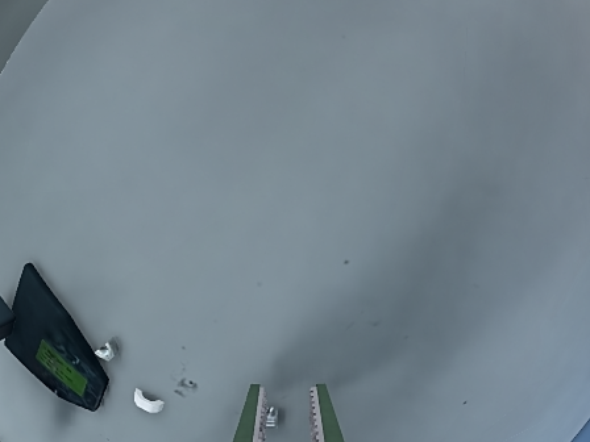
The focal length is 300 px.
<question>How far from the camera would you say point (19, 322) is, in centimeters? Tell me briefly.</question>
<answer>The distance from the camera to point (19, 322) is 13.7 centimeters.</answer>
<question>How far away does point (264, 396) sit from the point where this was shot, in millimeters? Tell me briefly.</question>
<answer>Measured from the camera, point (264, 396) is 127 millimeters away.</answer>
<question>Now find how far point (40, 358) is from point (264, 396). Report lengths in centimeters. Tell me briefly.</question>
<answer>Between point (264, 396) and point (40, 358), the distance is 16.7 centimeters.</answer>
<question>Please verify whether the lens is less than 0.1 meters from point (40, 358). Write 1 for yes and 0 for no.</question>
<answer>0</answer>
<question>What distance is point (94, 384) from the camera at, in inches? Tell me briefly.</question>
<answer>In this image, the depth of point (94, 384) is roughly 5.6 inches.</answer>
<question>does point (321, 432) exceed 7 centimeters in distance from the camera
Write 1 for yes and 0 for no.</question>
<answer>1</answer>
